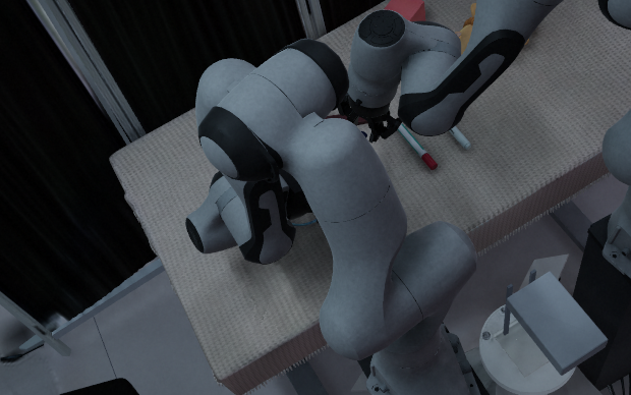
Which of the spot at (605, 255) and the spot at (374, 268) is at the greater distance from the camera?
The spot at (605, 255).
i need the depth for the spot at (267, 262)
140 cm.
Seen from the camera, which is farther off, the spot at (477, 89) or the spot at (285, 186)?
The spot at (285, 186).
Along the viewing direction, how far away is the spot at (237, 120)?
101 cm.
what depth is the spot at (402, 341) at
126 cm.
